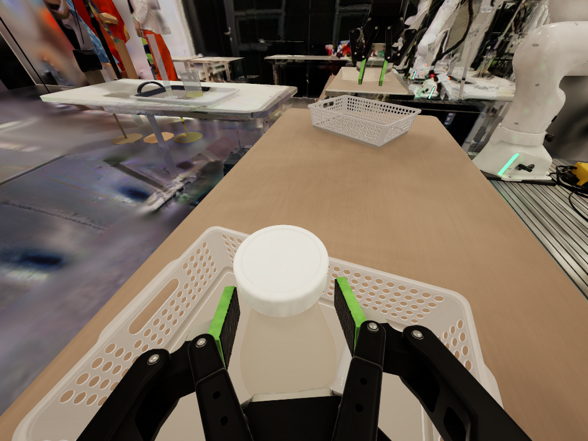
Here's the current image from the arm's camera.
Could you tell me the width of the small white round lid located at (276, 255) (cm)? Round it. 5 centimeters
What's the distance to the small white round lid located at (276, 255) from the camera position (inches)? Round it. 5 inches
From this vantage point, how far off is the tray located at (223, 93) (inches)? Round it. 48 inches
